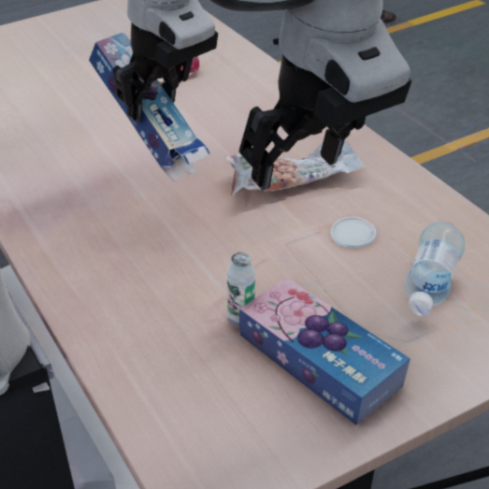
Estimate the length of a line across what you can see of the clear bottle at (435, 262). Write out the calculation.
Real size ≈ 5.6 cm
Edges: (416, 255), (455, 269)
Size in the image = √((455 − 416)² + (269 − 255)²) = 41 px
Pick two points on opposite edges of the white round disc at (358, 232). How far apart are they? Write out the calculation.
Real size ≈ 7.0 cm
Edges: (330, 232), (375, 232)
Size in the image = 375 − 330 = 45 px
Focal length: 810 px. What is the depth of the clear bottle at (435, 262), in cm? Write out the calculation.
Distance = focal length × real size / size in the image = 810 × 5.6 / 41 = 110.6 cm
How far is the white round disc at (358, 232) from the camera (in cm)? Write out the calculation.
Distance = focal length × real size / size in the image = 810 × 7.0 / 45 = 126.0 cm
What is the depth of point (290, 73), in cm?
77.6
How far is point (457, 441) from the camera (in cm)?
180.0
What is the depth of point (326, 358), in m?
1.005
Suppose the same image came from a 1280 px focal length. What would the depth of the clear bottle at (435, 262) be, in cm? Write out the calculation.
Distance = focal length × real size / size in the image = 1280 × 5.6 / 41 = 174.8 cm
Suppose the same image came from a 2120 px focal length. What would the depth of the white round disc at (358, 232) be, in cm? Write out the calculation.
Distance = focal length × real size / size in the image = 2120 × 7.0 / 45 = 329.8 cm
